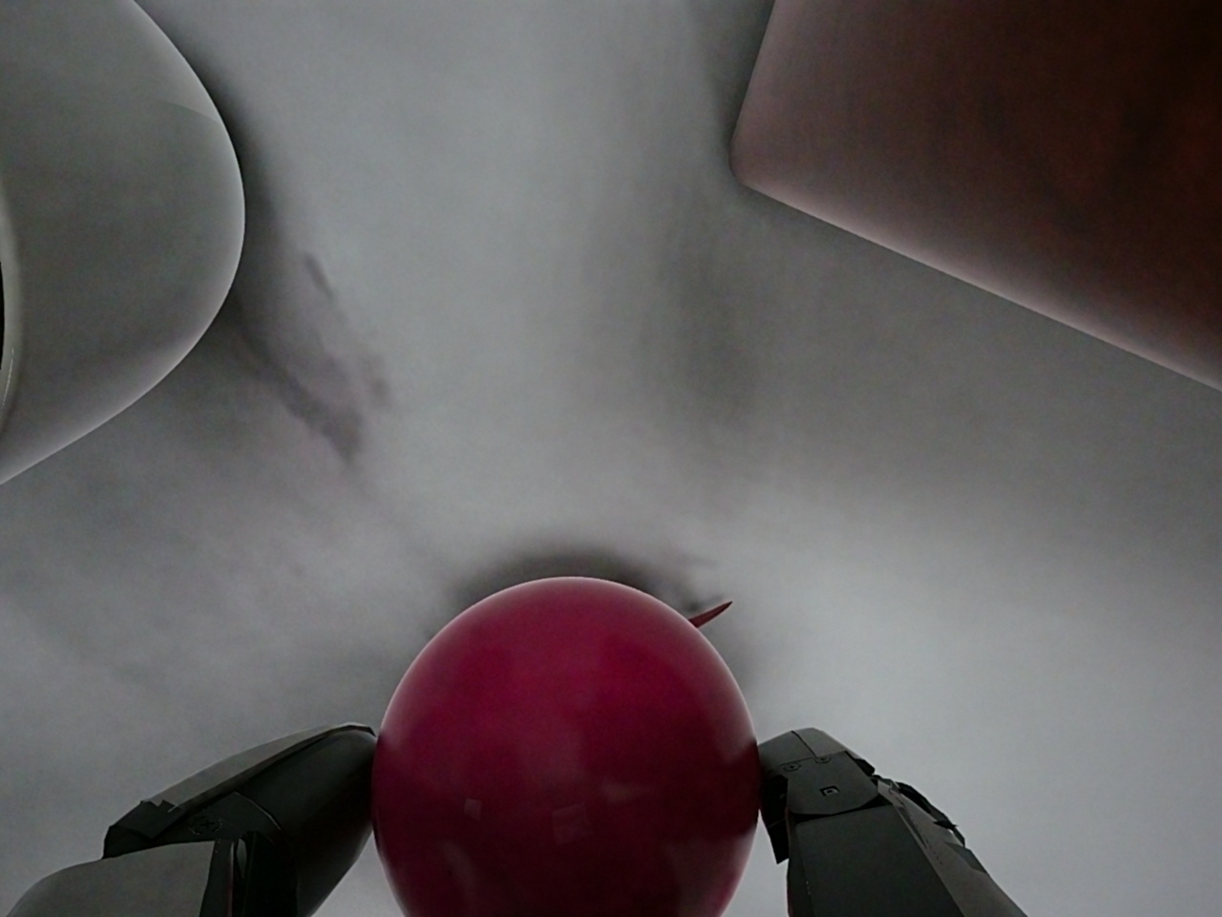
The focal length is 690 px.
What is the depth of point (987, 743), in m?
0.205
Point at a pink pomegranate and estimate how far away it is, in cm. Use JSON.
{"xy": [546, 785], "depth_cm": 10.7}
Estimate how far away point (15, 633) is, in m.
0.198
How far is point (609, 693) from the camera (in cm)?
11.5
